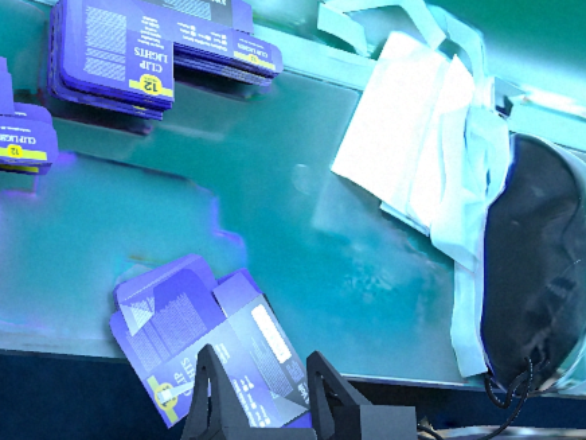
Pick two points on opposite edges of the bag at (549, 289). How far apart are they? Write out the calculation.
True span ~ 26.6 cm
Endpoints: (549, 141), (549, 392)
Span in the image = 392 - 141 = 251 px
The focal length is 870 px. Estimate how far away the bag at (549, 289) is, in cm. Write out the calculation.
Distance from the camera = focal length * true span / span in the image = 870 * 26.6 / 251 = 92.2 cm
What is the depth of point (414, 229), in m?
0.878
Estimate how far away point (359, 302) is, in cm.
80.8
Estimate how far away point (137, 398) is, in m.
1.471
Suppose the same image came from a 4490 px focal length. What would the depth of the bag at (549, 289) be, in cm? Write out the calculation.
Distance from the camera = focal length * true span / span in the image = 4490 * 26.6 / 251 = 475.8 cm
